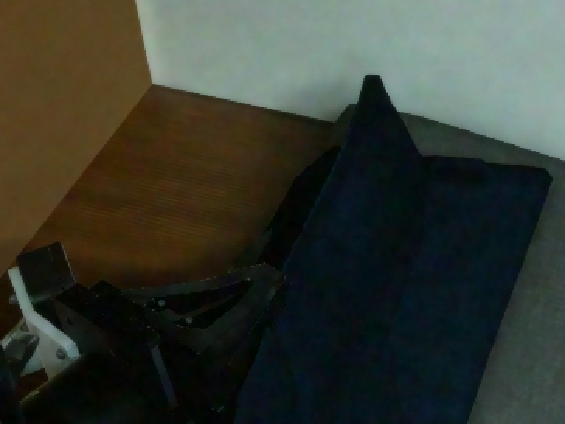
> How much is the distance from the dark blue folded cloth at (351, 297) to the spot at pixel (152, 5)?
260 millimeters.
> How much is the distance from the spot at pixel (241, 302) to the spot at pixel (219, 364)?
41 millimeters.
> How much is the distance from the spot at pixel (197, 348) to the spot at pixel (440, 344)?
153 millimeters.
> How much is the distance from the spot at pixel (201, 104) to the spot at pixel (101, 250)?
138 millimeters.
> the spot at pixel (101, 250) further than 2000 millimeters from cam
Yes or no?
No.
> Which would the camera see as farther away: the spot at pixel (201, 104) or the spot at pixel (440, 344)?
The spot at pixel (201, 104).
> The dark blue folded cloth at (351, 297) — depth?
848 millimeters.
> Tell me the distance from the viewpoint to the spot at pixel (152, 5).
1005 millimeters.
